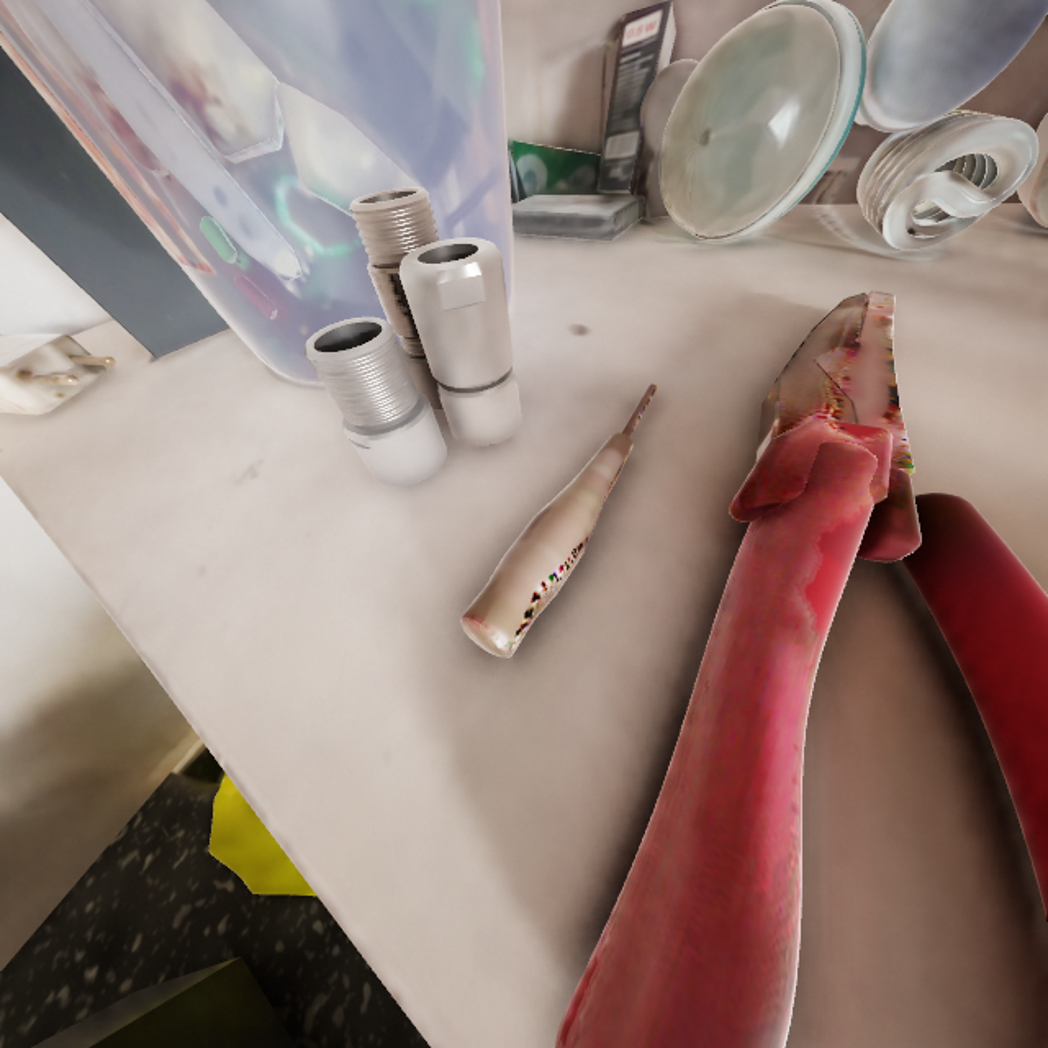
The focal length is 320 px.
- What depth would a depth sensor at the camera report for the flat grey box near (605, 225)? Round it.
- 23 cm
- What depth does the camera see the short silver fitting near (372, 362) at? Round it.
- 8 cm
